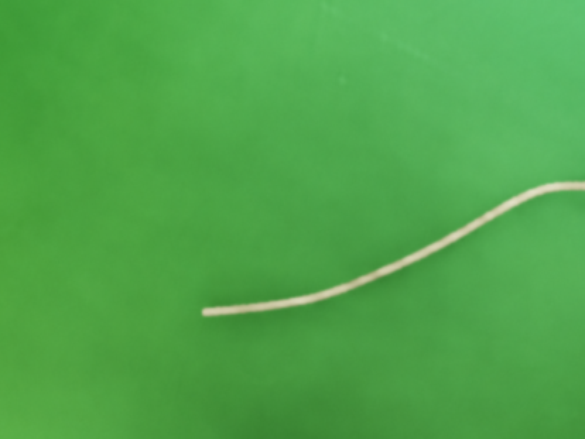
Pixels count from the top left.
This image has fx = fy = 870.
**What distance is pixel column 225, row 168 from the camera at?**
26 cm.

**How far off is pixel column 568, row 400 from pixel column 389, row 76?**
10 cm.

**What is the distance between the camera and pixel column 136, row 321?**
26 cm.

